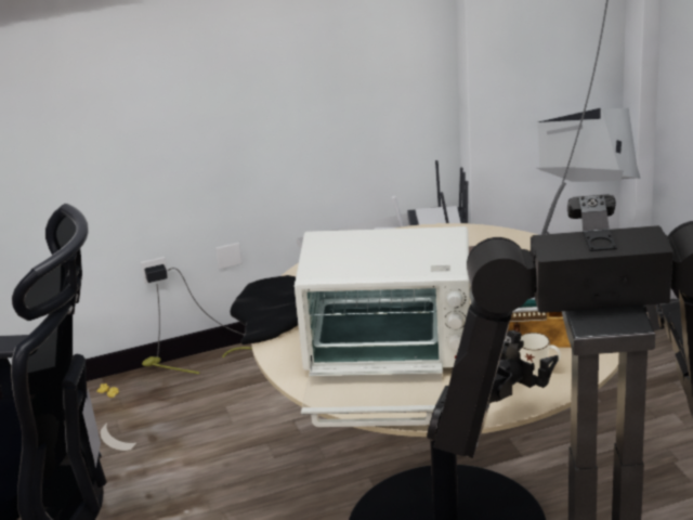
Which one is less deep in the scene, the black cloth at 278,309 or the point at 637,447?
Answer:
The point at 637,447 is the nearer one.
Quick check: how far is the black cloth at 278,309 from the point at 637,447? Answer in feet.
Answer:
4.0 ft or so.
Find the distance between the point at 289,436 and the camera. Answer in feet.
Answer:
Roughly 14.5 ft.
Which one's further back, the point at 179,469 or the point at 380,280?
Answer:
That would be the point at 179,469.
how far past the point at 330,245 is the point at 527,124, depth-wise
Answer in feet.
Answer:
Depth difference is 4.6 ft.
